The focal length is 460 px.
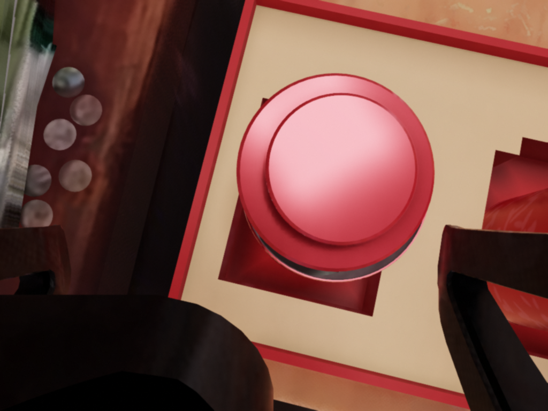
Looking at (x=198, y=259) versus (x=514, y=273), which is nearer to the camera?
(x=514, y=273)

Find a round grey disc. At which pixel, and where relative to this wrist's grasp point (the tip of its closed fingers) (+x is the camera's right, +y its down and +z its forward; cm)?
[60,133], offset (-15.5, -6.5, 24.1)

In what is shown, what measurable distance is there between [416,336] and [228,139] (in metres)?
0.178

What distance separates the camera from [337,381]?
0.333m

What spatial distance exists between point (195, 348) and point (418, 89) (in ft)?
1.068

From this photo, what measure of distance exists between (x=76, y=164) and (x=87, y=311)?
35.1 centimetres

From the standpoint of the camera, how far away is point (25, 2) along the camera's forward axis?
1.105ft

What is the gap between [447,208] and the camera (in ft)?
0.996

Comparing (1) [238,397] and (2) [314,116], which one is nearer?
(1) [238,397]

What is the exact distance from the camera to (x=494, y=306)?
90mm

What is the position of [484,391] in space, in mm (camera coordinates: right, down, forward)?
(36, 32, 78)

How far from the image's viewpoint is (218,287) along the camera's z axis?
298 millimetres

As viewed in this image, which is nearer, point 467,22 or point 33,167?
point 33,167

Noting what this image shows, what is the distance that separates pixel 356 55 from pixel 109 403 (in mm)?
324

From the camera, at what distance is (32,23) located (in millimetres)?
335

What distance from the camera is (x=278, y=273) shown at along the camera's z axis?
0.338 metres

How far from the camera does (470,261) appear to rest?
8.4 cm

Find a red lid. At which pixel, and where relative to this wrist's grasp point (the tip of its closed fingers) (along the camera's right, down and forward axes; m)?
(320,185), offset (0.026, -0.020, 0.099)

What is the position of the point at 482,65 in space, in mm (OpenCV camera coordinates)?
(144, -97, 317)
